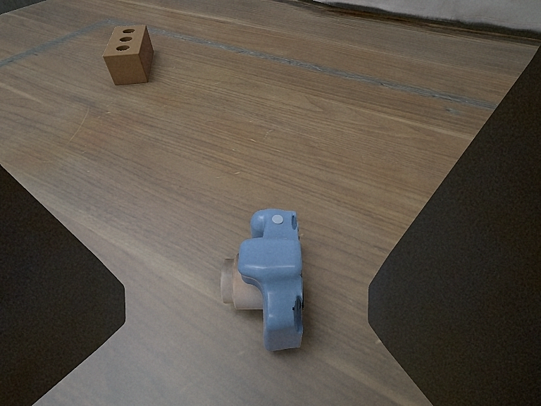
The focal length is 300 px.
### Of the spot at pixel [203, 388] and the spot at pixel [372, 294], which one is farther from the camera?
The spot at pixel [203, 388]

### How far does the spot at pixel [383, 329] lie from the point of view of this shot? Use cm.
7.8 cm

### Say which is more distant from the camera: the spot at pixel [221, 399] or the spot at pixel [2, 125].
The spot at pixel [2, 125]

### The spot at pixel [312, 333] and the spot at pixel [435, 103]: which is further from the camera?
The spot at pixel [435, 103]

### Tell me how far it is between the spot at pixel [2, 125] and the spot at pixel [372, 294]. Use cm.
44.5 cm

